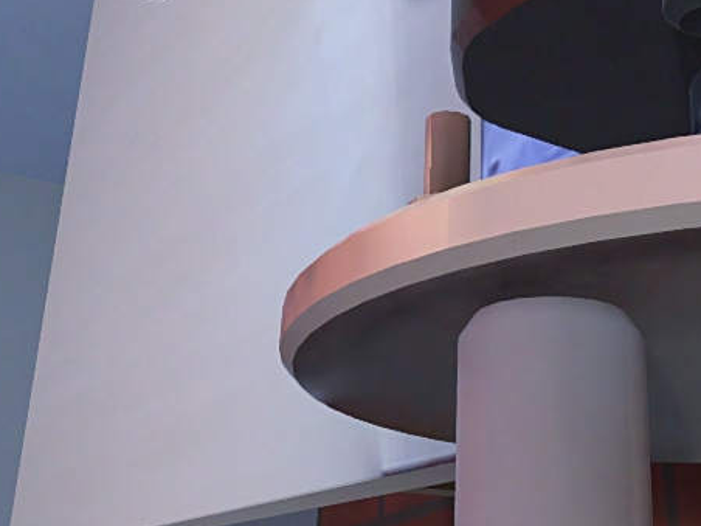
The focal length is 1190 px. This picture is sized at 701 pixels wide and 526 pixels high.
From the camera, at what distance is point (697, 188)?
115 mm

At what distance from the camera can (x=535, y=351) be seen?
0.441ft

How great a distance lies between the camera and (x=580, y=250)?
0.129 m

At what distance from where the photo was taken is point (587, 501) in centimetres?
12.9

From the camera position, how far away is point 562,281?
142mm

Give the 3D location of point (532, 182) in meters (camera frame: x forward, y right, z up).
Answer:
(0.126, 0.019, 0.009)

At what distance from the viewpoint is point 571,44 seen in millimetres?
187

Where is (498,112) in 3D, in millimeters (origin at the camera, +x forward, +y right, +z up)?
(214, 27, 27)

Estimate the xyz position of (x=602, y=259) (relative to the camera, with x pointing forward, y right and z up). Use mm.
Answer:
(134, 28, 0)

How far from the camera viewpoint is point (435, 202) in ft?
0.445

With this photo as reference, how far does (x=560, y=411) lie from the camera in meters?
0.132

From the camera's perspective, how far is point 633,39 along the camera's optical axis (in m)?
0.185
